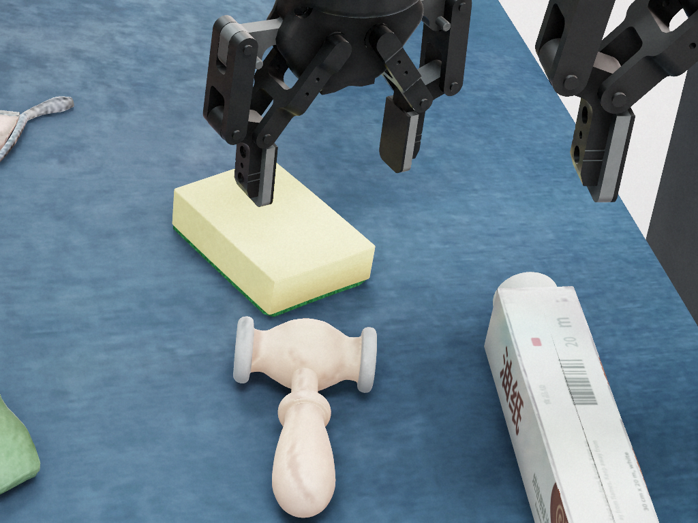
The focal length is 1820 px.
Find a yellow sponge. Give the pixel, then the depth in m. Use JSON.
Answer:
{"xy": [218, 214], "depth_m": 0.989}

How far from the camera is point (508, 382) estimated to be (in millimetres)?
910

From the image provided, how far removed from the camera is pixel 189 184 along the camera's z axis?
1.010 m

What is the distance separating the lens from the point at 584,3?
58.3cm

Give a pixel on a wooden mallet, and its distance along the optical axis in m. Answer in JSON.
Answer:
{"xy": [307, 358], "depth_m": 0.895}

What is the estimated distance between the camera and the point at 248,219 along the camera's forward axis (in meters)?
0.988

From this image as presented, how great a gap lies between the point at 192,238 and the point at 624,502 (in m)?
0.306

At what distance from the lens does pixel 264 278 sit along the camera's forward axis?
952mm

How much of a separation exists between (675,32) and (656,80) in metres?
0.019

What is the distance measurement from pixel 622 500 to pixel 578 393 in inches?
2.92

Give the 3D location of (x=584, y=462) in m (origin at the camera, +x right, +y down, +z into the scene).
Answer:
(0.108, 0.092, 0.833)

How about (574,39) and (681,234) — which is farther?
(681,234)

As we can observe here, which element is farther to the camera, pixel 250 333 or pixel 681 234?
pixel 681 234

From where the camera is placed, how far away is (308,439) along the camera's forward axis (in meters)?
0.846

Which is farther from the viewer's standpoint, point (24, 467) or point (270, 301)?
point (270, 301)

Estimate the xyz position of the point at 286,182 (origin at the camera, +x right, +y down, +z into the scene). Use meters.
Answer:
(-0.035, -0.044, 1.021)

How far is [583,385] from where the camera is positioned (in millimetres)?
879

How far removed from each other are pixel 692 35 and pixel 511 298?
353 mm

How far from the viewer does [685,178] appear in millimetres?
1320

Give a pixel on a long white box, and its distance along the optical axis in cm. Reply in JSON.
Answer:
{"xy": [531, 363], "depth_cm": 88.9}

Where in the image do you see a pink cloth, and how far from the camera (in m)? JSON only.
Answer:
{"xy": [56, 107], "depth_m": 1.101}
